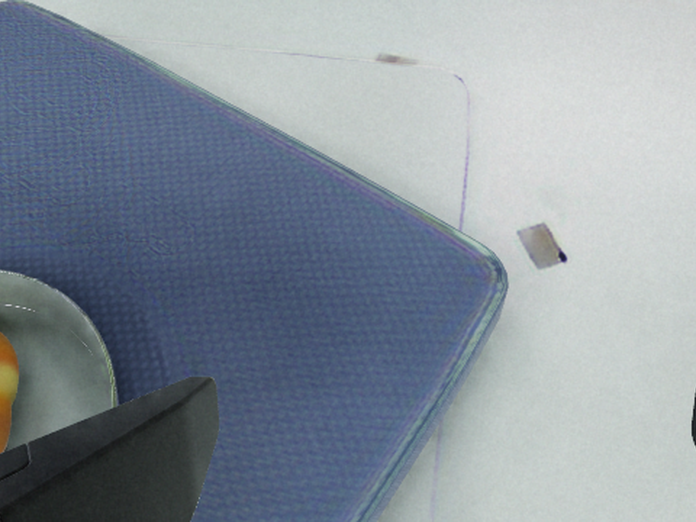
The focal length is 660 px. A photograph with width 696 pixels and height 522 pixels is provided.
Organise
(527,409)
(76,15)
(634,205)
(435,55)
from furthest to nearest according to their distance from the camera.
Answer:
(76,15)
(435,55)
(634,205)
(527,409)

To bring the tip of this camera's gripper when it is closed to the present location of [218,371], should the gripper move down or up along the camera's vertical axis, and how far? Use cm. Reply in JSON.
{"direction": "down", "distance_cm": 2.9}

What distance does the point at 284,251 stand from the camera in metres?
0.359

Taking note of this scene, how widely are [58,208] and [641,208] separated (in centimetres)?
35.6

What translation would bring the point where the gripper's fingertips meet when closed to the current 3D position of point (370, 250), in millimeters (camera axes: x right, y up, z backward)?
(-5, 31, -248)

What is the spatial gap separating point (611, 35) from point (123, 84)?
36.1 centimetres

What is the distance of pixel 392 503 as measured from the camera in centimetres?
33.8

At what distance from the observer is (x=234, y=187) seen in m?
0.386

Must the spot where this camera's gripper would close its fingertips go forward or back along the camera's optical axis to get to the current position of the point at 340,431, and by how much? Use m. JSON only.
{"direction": "forward", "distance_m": 0.200}

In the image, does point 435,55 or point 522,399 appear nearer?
point 522,399

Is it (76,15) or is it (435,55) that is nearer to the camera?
(435,55)

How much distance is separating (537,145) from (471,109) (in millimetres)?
55

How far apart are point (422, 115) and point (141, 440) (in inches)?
16.39

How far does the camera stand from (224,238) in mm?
365

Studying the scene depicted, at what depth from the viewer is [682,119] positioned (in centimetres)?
45.4

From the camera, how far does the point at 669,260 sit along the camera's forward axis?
1.303 feet

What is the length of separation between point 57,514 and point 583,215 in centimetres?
39.8

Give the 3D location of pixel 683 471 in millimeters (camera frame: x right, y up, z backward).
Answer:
(174, -110, -333)

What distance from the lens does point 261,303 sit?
0.342 metres

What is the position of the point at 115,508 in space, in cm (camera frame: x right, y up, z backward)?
(-2.8, -2.9, -8.0)

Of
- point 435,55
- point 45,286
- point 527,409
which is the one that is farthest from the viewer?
point 435,55

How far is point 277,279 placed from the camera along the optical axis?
0.349 m

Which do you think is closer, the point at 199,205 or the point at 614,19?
the point at 199,205

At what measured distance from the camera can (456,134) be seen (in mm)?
462

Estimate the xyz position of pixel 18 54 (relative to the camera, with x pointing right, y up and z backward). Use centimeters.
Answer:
(-22.4, 14.0, -45.9)

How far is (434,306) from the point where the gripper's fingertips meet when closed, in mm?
231

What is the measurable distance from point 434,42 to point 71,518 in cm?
49.1
